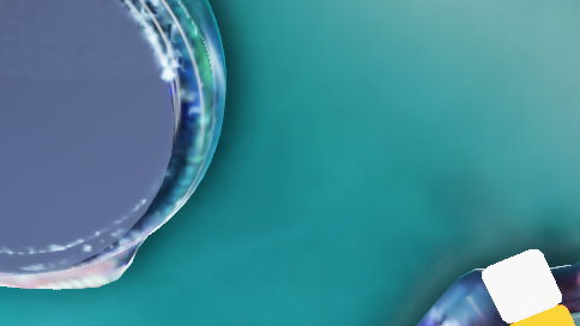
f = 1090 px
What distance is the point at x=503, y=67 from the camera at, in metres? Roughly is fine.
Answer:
0.13 m
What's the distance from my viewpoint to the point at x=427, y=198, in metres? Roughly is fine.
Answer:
0.14 m
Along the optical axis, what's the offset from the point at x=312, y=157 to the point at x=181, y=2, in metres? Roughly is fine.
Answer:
-0.02 m
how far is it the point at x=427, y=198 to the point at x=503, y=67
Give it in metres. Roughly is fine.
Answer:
0.02 m
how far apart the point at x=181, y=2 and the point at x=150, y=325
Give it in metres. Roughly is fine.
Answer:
0.05 m
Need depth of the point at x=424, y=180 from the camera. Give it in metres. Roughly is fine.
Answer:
0.14 m
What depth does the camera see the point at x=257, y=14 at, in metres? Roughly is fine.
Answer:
0.13 m
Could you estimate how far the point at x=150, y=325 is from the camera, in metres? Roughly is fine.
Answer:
0.15 m
